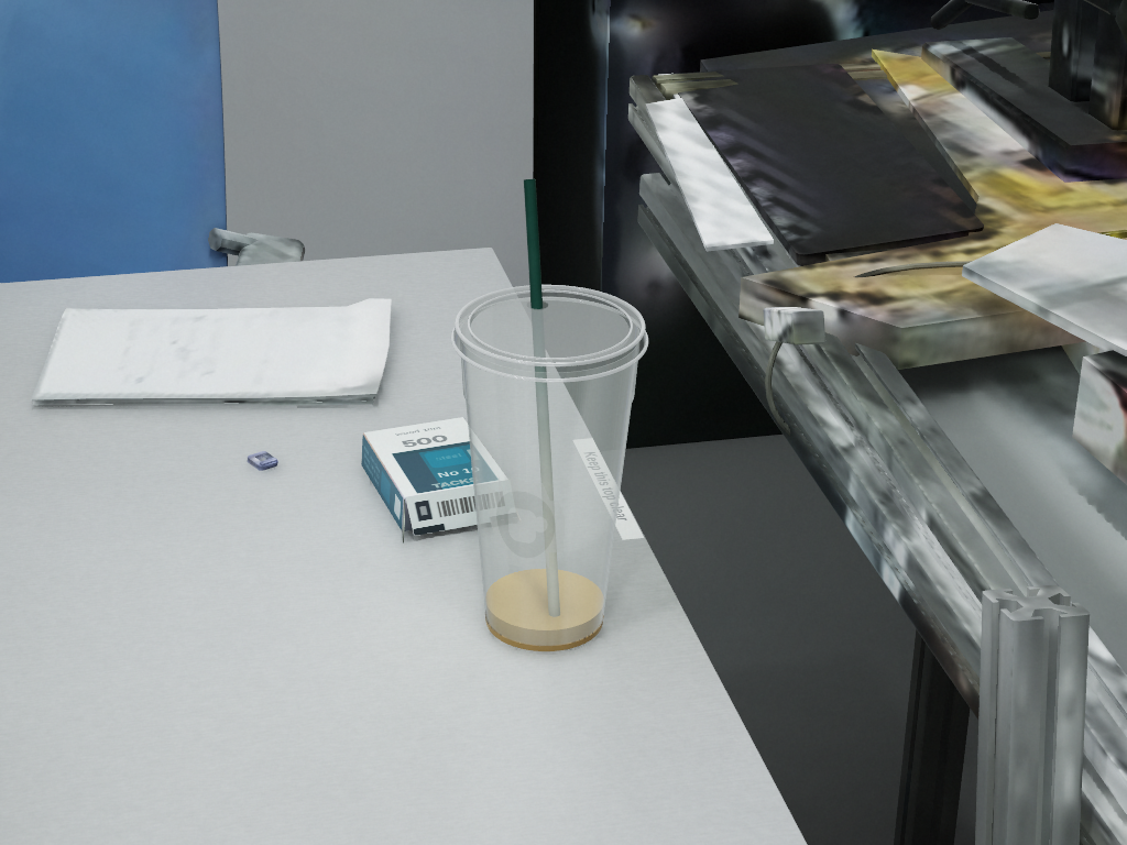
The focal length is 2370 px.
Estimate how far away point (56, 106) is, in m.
1.83
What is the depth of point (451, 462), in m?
1.36
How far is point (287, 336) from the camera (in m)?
1.54
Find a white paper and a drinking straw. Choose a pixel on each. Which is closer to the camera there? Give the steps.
White paper: pixel (100, 339), depth ≈ 153.0 cm
Drinking straw: pixel (529, 198), depth ≈ 118.7 cm
Comparison: 118.7 < 153.0
Answer: drinking straw
